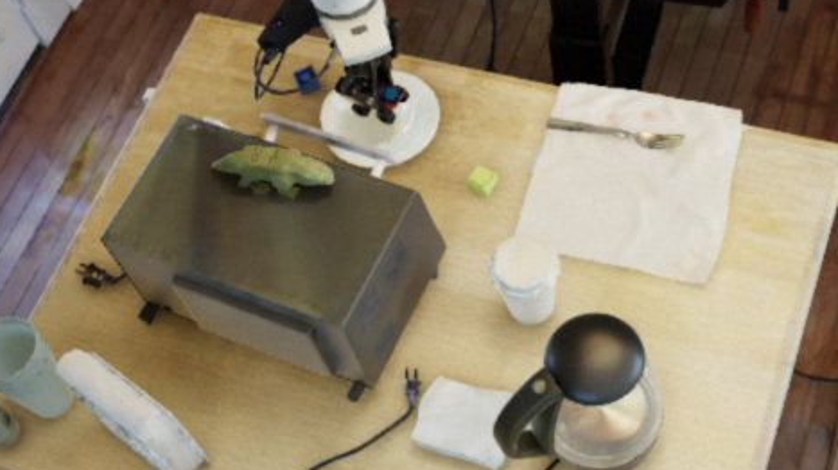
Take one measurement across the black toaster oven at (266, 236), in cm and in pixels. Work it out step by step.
Actual span ≈ 39.5 cm
Endpoints: (134, 186), (421, 296)
Span in pixels = √((421 - 134)² + (296 - 186)²) = 307 px
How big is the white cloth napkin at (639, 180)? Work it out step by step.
Actual span ≈ 27.8 cm
Endpoints: (534, 156), (728, 200)
Span in pixels = √((728 - 534)² + (200 - 156)²) = 199 px
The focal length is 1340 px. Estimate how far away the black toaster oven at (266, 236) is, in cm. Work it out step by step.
Depth = focal length × actual span / span in pixels = 1340 × 39.5 / 307 = 172.4 cm
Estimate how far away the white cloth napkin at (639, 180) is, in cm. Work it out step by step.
Depth = focal length × actual span / span in pixels = 1340 × 27.8 / 199 = 187.2 cm
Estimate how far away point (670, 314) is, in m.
1.755
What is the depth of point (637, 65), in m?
2.922
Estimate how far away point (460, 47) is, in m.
3.183
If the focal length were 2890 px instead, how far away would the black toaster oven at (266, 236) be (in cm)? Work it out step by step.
Depth = focal length × actual span / span in pixels = 2890 × 39.5 / 307 = 371.8 cm
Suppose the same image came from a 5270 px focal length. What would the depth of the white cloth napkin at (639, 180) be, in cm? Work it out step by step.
Depth = focal length × actual span / span in pixels = 5270 × 27.8 / 199 = 736.2 cm
